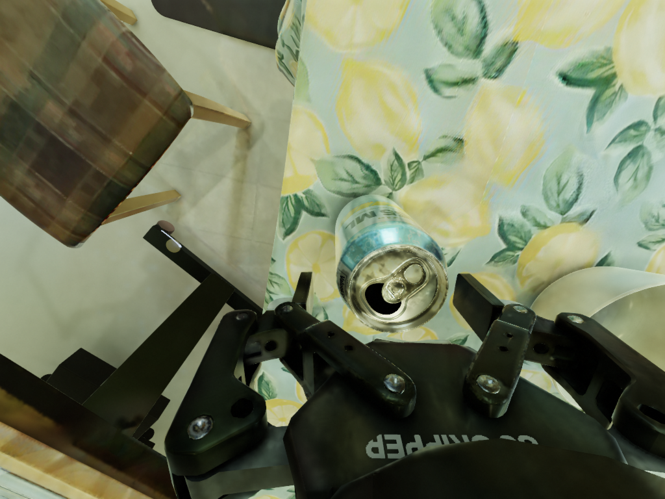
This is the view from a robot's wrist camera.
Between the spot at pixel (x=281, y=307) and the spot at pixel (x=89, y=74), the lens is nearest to the spot at pixel (x=281, y=307).
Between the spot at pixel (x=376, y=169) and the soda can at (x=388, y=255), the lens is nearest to the soda can at (x=388, y=255).
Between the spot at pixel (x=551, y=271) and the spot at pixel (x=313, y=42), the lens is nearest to the spot at pixel (x=313, y=42).
